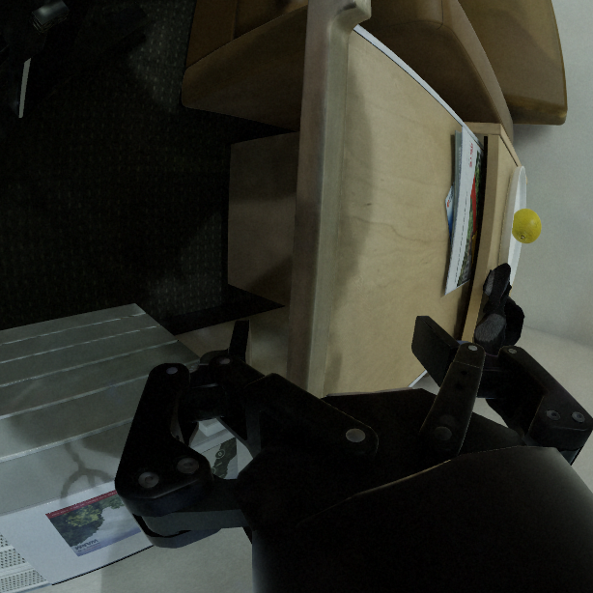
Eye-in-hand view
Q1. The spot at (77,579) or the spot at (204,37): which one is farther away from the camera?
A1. the spot at (204,37)

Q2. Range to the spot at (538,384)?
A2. Looks like 9.0 cm.

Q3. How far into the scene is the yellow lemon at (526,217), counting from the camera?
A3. The camera is 45.5 cm from the yellow lemon at (526,217).

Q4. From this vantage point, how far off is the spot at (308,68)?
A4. The depth is 15.6 cm.

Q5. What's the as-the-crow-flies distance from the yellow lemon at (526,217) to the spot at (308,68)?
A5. Around 50.0 cm.

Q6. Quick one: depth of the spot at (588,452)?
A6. Roughly 35.0 cm.

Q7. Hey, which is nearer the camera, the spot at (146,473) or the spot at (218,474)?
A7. The spot at (146,473) is closer.

